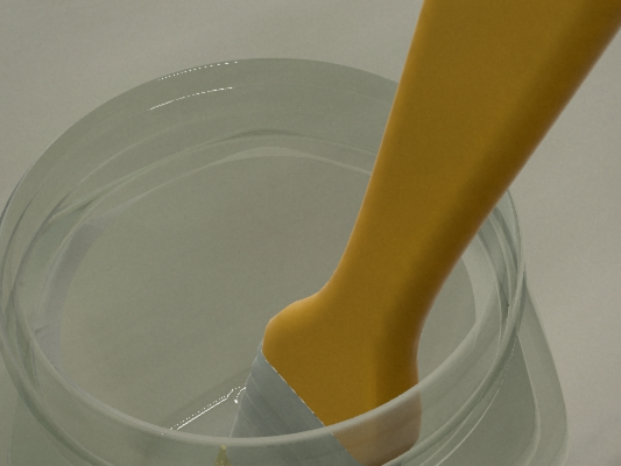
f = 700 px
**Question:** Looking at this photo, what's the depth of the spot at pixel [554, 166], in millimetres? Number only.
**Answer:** 214

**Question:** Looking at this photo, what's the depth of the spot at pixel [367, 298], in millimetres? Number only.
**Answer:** 74

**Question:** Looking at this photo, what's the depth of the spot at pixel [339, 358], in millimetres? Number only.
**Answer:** 80

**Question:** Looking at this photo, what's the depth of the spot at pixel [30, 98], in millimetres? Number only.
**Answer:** 240

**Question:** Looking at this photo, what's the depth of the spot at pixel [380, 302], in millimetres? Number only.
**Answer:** 73

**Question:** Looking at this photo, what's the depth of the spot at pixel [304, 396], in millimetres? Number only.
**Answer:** 86

